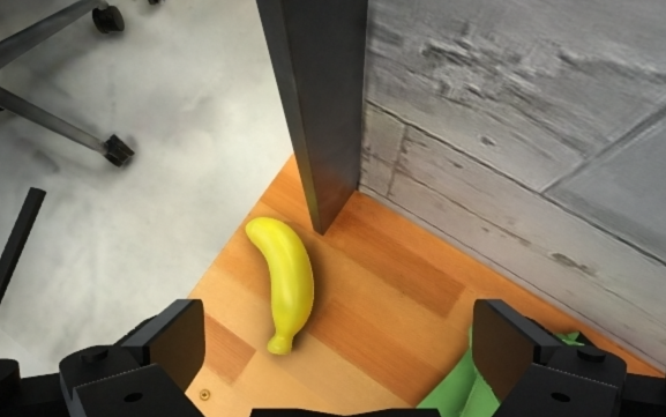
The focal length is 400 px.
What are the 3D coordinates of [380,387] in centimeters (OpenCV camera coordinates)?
(3.2, 12.1, 26.4)

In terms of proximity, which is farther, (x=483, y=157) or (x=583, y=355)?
(x=483, y=157)

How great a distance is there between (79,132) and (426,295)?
0.895m

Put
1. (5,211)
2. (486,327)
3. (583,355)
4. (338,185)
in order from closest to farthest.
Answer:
(583,355) < (486,327) < (338,185) < (5,211)

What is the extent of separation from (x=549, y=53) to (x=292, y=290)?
0.190 m

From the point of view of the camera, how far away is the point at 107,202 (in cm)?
93.8

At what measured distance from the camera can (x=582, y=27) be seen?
0.342ft

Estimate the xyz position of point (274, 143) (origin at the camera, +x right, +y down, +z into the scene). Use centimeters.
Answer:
(-14.0, -15.3, 95.5)

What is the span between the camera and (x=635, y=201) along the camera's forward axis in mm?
145

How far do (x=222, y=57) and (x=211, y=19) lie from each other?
123 mm

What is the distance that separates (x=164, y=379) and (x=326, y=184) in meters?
0.167

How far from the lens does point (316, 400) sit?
26.4cm

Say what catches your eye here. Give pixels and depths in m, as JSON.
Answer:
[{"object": "yellow banana", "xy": [297, 273], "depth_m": 0.258}]

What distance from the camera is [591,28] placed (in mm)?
103

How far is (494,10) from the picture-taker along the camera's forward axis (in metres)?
0.115

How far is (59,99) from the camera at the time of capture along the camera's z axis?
3.370 feet

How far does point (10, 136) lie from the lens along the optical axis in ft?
3.297

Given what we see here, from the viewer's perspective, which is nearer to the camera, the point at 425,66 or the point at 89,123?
the point at 425,66
